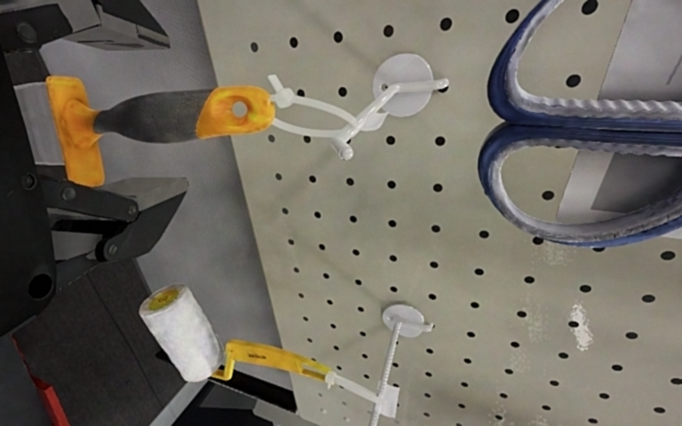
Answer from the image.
Q1. For the fingers to point straight at the orange putty knife @ <55, 104>, how much horizontal and vertical travel is needed?
a. left by 7.1cm and up by 0.7cm
b. right by 7.1cm and up by 0.7cm
A1. a. left by 7.1cm and up by 0.7cm

Q2. What movement along the gripper's own three axes takes its tips to the spot at pixel <393, 197>?
a. right by 11.8cm, up by 5.1cm and forward by 5.8cm
b. left by 11.8cm, down by 5.1cm and forward by 5.8cm
c. right by 11.8cm, down by 5.1cm and forward by 5.8cm
d. left by 11.8cm, up by 5.1cm and forward by 5.8cm
A2. c. right by 11.8cm, down by 5.1cm and forward by 5.8cm

Q3. Does the spot at pixel <37, 356> appear on the left or right relative to the tool tip?
a. right
b. left
A3. b. left

Q4. the move, not forward, that aims the claw at the spot at pixel <663, 360>?
a. left by 27.8cm and up by 13.9cm
b. right by 27.8cm and up by 13.9cm
c. left by 27.8cm and down by 13.9cm
d. right by 27.8cm and down by 13.9cm
A4. d. right by 27.8cm and down by 13.9cm

Q5. How far would my fingertips travel in a straight line to get to the paint roller @ <181, 311>?
a. 24.6cm
b. 15.7cm
A5. b. 15.7cm

